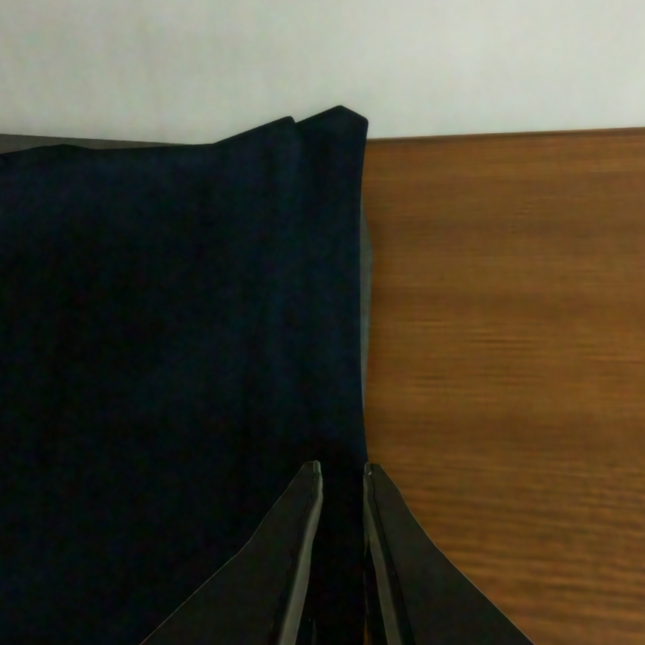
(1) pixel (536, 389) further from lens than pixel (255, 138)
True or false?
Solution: false
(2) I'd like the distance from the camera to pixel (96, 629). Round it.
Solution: 10 cm
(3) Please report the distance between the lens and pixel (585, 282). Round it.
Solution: 16 cm
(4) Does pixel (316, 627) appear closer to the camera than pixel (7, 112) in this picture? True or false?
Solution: true
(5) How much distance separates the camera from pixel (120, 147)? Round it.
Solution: 21 cm
